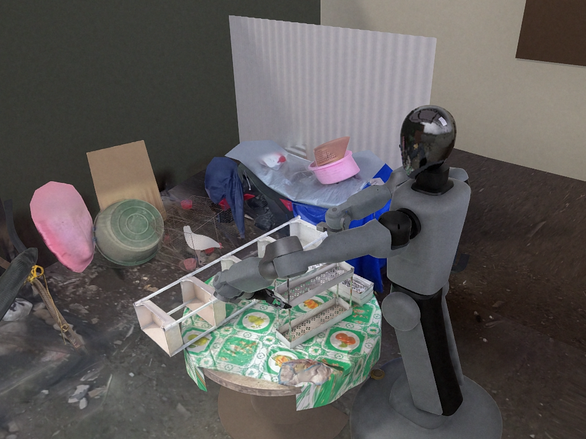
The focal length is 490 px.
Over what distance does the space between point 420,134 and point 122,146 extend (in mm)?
2367

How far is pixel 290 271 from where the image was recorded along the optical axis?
1.340m

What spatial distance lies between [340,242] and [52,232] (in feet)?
7.575

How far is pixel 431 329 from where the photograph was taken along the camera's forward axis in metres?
1.778

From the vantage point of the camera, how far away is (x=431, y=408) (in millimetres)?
1850

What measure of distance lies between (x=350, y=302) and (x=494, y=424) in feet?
2.391

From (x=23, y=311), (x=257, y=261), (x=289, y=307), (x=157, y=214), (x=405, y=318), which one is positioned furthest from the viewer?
(x=157, y=214)

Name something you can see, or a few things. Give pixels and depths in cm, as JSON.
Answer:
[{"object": "patterned rag", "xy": [302, 370], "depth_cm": 181.7}, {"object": "green basin", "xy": [121, 240], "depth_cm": 317.8}, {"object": "pink plastic basin", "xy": [329, 172], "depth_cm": 285.9}]

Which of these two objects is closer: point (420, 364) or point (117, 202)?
point (420, 364)

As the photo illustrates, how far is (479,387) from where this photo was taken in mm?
2097

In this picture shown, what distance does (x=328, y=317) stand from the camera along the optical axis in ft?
6.845

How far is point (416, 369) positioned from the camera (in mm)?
1824

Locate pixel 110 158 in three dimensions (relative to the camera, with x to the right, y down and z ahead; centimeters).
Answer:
(-120.2, -40.1, 322.8)

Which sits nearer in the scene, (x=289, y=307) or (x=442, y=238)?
(x=442, y=238)

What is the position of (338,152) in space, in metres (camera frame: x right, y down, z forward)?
(0.265, -0.392, 2.864)

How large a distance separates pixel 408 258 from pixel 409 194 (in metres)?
0.228

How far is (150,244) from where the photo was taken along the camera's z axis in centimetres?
325.2

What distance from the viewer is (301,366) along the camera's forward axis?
6.010 feet
